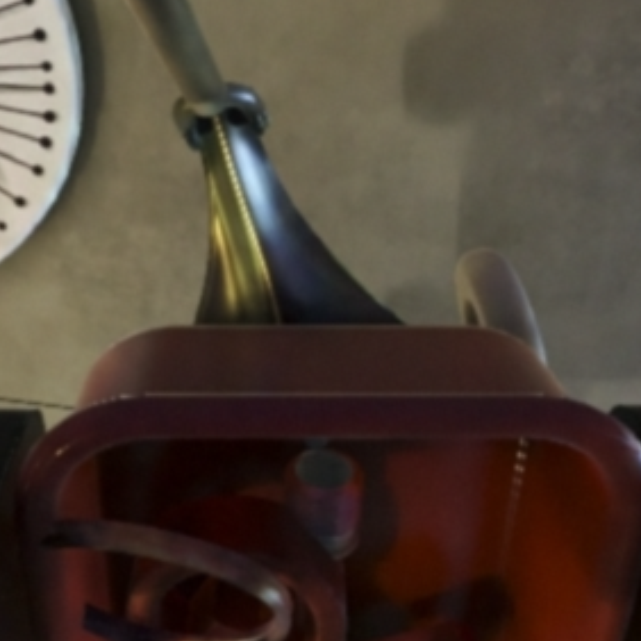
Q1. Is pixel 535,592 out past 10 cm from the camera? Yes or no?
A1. no

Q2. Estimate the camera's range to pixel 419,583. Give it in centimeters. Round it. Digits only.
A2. 9

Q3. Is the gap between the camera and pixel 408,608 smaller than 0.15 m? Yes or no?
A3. yes

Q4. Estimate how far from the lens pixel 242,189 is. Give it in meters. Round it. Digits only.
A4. 0.07

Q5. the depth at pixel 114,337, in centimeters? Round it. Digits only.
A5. 19

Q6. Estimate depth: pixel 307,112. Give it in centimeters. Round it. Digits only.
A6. 17

